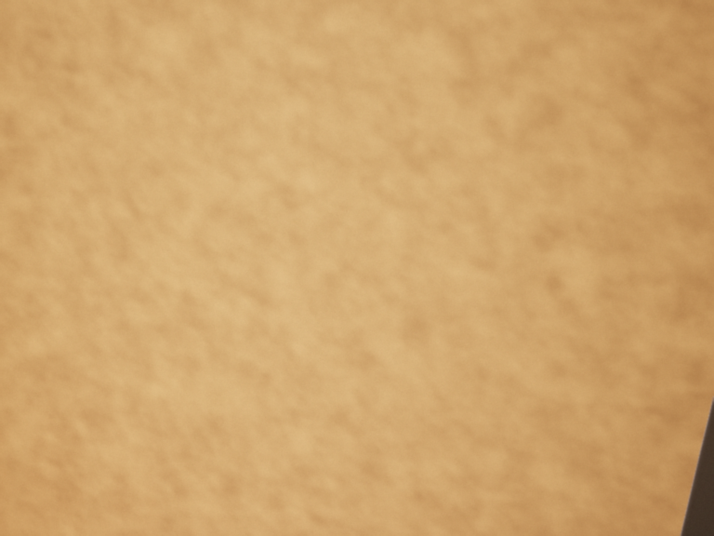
<question>More than 30 cm between the camera and the spot at 271,497? Answer in JSON.</question>
<answer>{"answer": true}</answer>
<question>Is it the case that the spot at 282,489 lies farther from the camera than the spot at 384,44? Answer in JSON.</question>
<answer>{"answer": true}</answer>
<question>Give me the direct distance from the spot at 136,150 to the spot at 384,44. Measure in cm. Answer in JSON.</question>
<answer>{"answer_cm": 5.9}</answer>
<question>Measure how far the spot at 150,349 and the spot at 453,450 are from each other. Measure in cm. Answer in JSON.</question>
<answer>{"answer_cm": 6.0}</answer>
<question>depth from camera for the spot at 150,349
Measure in cm. Answer in JSON.</question>
<answer>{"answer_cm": 48.2}</answer>
<question>I'd like to know the distance between the spot at 282,489 and the spot at 638,489. Measure in cm. Answer in JSON.</question>
<answer>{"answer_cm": 7.2}</answer>
